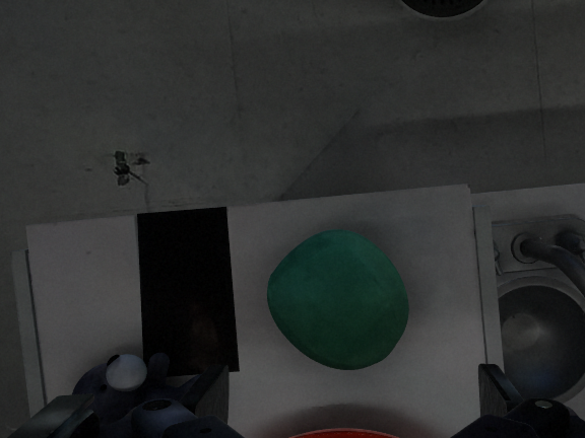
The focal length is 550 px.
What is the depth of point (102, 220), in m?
0.291
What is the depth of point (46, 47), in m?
1.099
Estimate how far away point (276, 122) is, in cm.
110.4
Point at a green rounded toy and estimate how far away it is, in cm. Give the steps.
Pixel: (331, 270)
Edges: (291, 251), (391, 351)
Span in the image = √((391 − 291)² + (351 − 251)²) = 141 px
True span ≈ 6.5 cm
Distance = focal length × true span ÷ span in the image = 550 × 6.5 ÷ 141 = 25.4 cm
